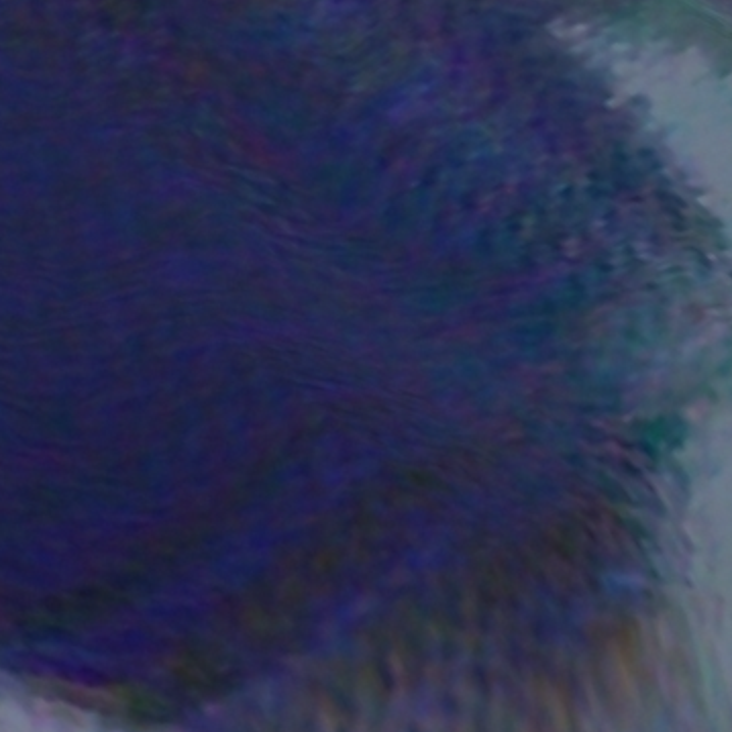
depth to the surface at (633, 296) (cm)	54.9
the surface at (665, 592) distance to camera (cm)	51.6
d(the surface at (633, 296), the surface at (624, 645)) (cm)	5.8
